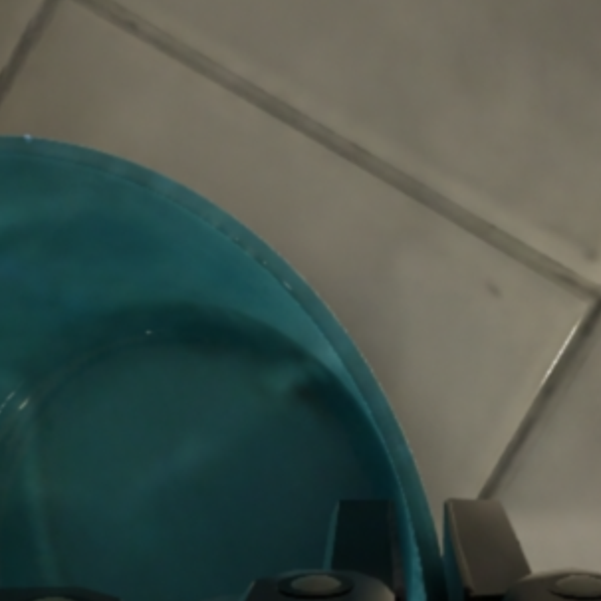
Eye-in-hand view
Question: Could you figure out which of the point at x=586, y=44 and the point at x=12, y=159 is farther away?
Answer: point at x=586, y=44

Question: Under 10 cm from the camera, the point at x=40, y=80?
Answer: no

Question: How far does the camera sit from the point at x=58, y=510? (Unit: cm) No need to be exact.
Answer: 18

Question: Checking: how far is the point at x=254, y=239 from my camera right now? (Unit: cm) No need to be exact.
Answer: 12

